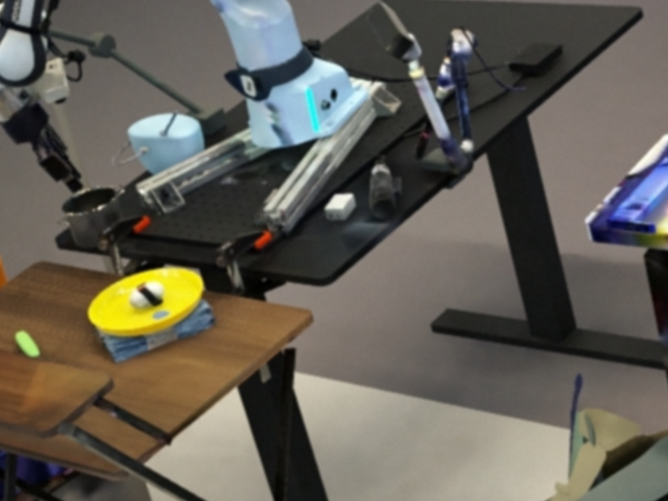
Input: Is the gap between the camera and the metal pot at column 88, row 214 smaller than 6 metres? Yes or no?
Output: Yes.
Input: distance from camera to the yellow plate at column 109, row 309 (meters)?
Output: 3.40
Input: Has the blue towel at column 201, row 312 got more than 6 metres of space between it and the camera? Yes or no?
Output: No.
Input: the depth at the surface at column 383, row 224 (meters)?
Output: 3.42
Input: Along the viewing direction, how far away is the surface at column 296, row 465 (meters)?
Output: 3.73
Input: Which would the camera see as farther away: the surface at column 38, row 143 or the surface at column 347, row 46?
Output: surface at column 347, row 46
